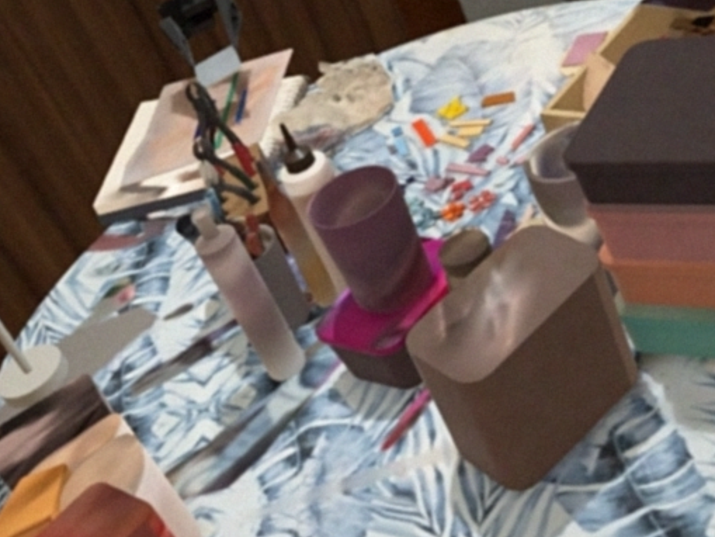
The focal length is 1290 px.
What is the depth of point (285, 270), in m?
1.52
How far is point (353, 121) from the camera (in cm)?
180.9
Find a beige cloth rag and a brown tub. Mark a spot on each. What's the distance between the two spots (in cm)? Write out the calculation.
Beige cloth rag: pixel (351, 108), depth ~ 181.3 cm
Brown tub: pixel (504, 357), depth ~ 114.1 cm
Difference across the image ~ 39.8 cm
Depth difference = 181.3 - 114.1 = 67.2 cm
Distance = sqrt(difference across the image**2 + depth difference**2) = sqrt(39.8**2 + 67.2**2) = 78.1 cm
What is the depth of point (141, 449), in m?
1.30
